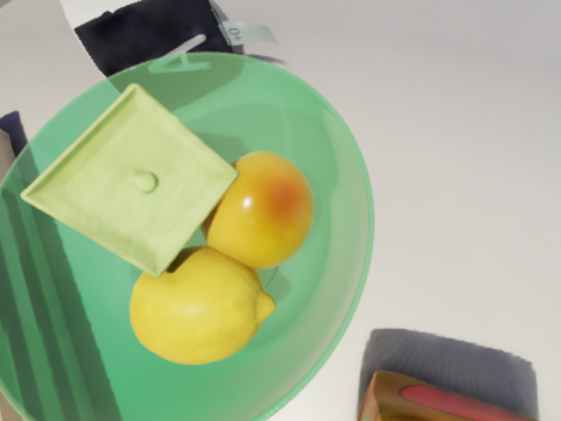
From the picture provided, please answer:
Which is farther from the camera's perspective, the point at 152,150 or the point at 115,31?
the point at 115,31

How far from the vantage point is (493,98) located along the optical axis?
216mm

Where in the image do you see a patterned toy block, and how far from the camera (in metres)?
(124, 4), 0.175 metres

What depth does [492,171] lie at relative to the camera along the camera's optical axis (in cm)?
19.8

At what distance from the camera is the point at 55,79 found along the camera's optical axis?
10.75 inches

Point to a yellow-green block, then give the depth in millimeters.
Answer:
[154, 176], 129 millimeters

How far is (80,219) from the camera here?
0.118 metres

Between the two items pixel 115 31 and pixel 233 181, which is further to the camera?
pixel 115 31

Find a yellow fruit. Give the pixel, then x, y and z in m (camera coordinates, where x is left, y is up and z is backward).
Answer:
[219,311], at (0.024, -0.040, -0.136)

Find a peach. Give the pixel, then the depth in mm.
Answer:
[252,231], 142 mm

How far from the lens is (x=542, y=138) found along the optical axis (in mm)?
201

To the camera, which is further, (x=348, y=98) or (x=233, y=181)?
(x=348, y=98)

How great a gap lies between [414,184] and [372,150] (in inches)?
1.42

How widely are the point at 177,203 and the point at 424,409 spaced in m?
0.114

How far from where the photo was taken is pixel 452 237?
187mm

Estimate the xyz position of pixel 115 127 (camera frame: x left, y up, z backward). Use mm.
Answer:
(59, 31, -121)

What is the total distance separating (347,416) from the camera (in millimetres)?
165

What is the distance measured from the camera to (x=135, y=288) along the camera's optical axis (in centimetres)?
15.0

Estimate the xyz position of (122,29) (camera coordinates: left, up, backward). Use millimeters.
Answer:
(87, 102, -182)

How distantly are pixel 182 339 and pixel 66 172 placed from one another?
75mm

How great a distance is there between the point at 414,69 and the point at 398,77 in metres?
0.014
